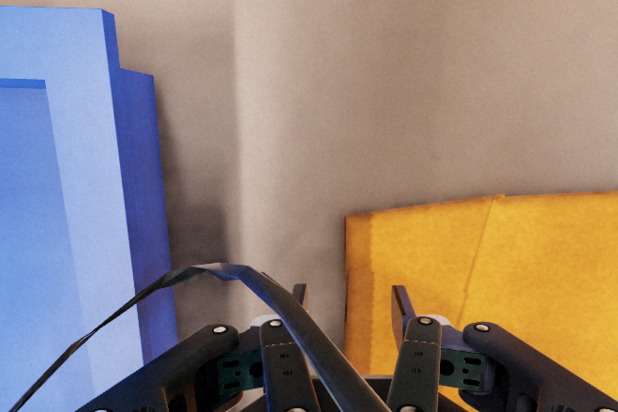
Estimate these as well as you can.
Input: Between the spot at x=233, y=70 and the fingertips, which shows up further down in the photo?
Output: The fingertips
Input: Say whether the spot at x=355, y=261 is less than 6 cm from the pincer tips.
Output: Yes
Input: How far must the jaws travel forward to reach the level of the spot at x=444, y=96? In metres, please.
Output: About 0.037 m
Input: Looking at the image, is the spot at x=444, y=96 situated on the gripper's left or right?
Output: Right
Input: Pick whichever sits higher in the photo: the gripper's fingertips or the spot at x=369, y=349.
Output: The gripper's fingertips
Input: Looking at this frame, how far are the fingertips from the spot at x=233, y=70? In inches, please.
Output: About 4.9 in
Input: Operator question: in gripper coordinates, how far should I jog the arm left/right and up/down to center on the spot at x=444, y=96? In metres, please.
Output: Right by 0.047 m; up by 0.093 m
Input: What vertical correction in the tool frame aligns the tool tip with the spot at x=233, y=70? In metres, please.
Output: Up by 0.104 m
